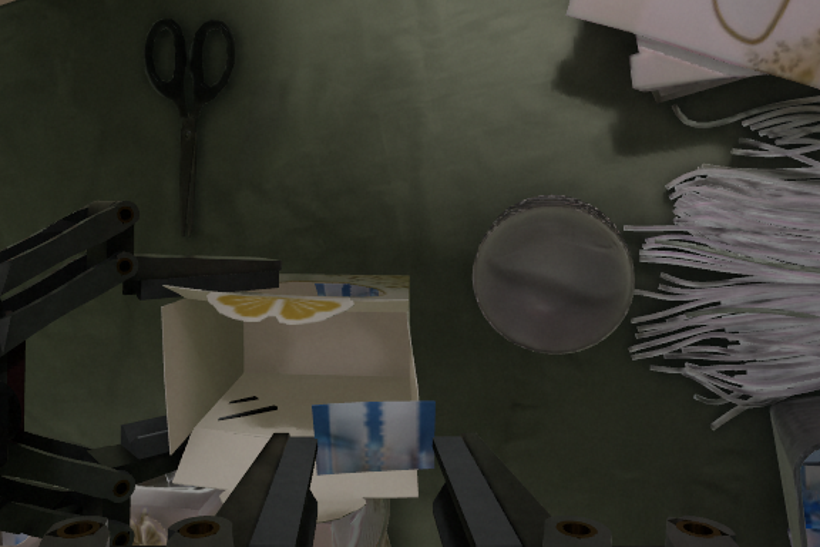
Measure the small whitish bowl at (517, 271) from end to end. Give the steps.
Physical size ≈ 8.2 cm
Edges: (472, 279), (634, 279)
Apparent size = 634 − 472 = 162 px
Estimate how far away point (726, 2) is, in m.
0.316
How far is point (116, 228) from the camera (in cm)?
22.2
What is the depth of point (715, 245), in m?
0.357
